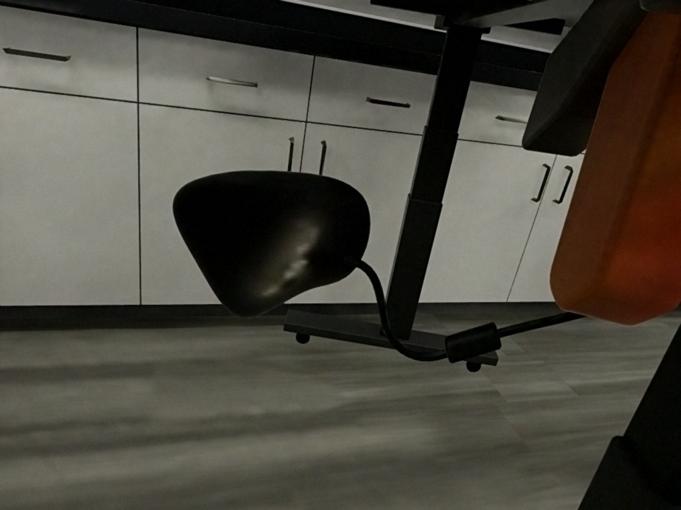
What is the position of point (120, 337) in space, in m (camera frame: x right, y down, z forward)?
(-0.625, 0.234, 1.385)

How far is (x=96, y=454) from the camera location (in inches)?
40.04

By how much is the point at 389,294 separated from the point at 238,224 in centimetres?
103.3

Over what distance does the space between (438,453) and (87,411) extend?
829 millimetres

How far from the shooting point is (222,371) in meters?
1.32

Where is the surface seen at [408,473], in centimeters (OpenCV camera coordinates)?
(15.3, 49.7, 110.3)

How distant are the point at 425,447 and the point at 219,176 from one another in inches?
43.28

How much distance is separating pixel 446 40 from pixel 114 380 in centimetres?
112.1

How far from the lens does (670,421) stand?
20.1 cm

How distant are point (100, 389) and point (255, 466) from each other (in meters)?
0.44

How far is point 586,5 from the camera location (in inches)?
17.51

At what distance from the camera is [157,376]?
1.26m

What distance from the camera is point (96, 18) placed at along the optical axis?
1056 millimetres

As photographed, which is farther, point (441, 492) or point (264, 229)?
point (441, 492)

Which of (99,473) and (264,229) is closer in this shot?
(264,229)

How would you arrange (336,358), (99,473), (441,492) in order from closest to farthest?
(99,473)
(441,492)
(336,358)

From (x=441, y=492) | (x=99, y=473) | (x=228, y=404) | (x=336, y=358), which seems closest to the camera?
(x=99, y=473)

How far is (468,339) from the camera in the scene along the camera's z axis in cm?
25.8

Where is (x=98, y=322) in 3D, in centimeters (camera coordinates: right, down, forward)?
(-71.2, 19.8, 142.9)

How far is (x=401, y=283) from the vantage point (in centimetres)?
124.7

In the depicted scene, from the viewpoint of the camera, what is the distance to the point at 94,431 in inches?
42.08

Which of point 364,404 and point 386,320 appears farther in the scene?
point 364,404

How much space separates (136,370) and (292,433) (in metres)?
0.45
